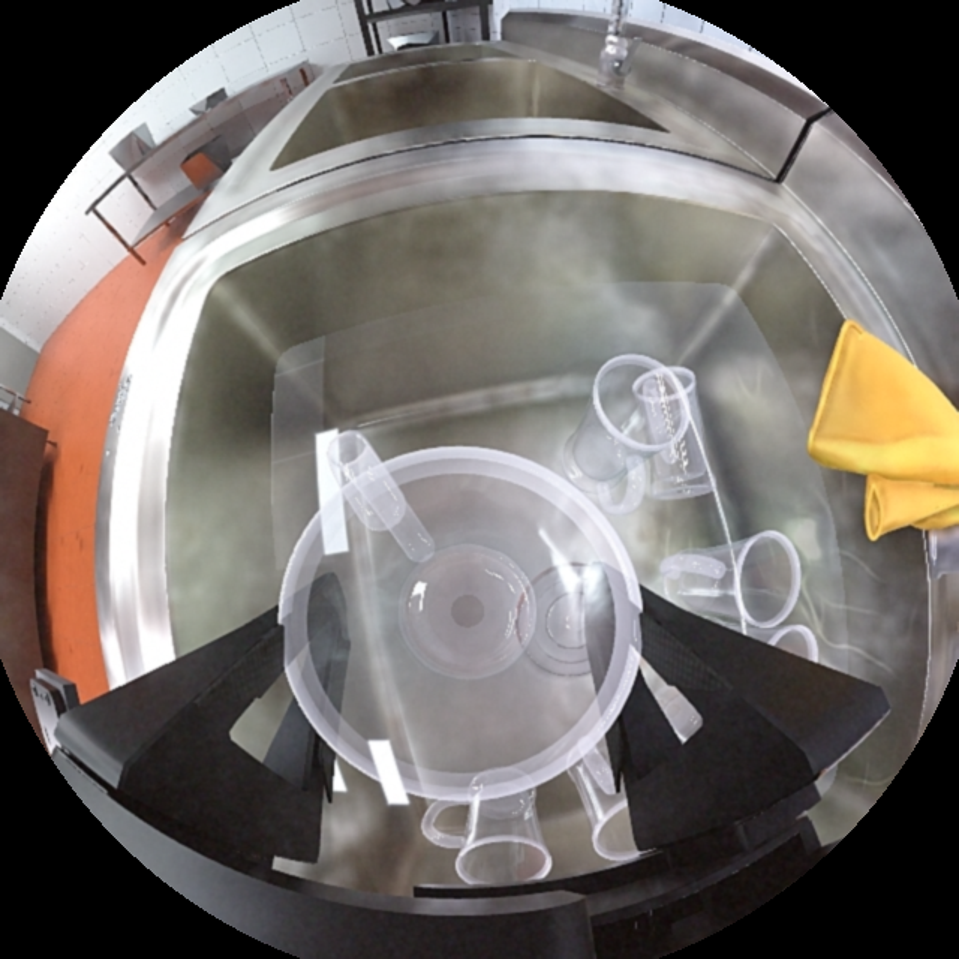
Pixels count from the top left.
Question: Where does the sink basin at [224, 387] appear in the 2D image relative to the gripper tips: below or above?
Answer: In the 2D image, the sink basin at [224, 387] is above the gripper tips.

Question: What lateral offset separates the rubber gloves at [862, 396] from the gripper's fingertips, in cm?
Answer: Best guess: 23.7 cm right.

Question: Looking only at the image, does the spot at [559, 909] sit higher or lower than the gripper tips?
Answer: In the image, the spot at [559, 909] appears lower than the gripper tips.

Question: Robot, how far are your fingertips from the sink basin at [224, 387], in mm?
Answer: Roughly 187 mm.

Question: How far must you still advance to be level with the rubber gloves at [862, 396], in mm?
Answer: 45 mm or so.

